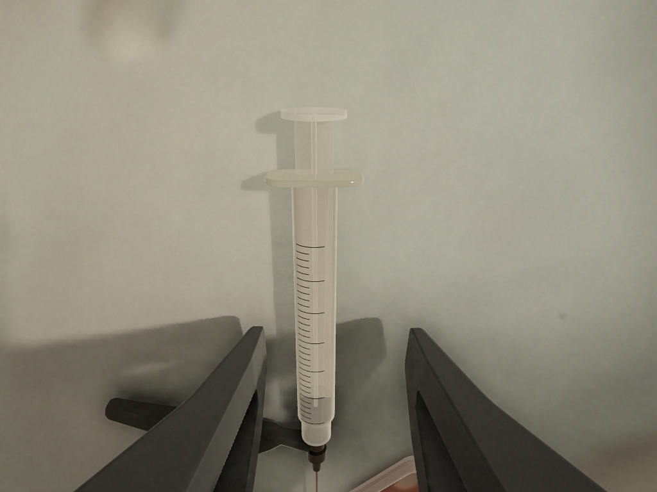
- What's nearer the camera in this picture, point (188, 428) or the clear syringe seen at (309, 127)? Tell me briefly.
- Point (188, 428), I think.
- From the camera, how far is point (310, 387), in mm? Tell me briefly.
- 117 millimetres from the camera.
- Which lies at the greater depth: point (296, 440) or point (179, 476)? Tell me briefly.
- Looks like point (296, 440).
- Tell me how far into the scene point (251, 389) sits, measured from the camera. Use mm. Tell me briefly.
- Roughly 93 millimetres.
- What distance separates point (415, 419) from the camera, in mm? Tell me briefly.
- The depth is 102 millimetres.
